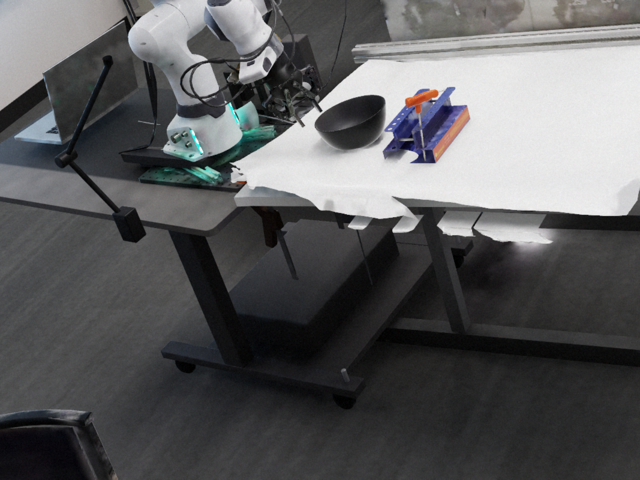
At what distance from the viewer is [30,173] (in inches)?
119.74

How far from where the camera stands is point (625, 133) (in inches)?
82.85

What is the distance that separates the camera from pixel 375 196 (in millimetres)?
2134

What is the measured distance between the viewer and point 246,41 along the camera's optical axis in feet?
7.226

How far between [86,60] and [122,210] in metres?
0.672

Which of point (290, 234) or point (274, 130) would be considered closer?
point (274, 130)

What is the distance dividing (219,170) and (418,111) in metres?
0.683

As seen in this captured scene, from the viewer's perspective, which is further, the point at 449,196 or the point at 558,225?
the point at 558,225

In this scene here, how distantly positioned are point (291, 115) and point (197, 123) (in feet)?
1.265

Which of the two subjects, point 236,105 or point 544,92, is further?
point 236,105

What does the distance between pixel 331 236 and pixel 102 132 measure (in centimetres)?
81.7

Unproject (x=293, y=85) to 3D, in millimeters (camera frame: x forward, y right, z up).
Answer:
(2301, -58, 337)

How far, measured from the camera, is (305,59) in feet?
10.767

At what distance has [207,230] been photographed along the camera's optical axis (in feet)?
8.078

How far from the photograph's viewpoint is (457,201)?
2041 mm

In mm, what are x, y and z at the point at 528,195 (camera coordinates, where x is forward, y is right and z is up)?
(2009, 395, 84)

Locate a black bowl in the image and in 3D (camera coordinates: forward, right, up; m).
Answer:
(358, 125), at (2.323, 0.086, 0.251)

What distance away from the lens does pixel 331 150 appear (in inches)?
95.29

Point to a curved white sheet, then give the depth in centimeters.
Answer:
[246, 119], 274.8 centimeters
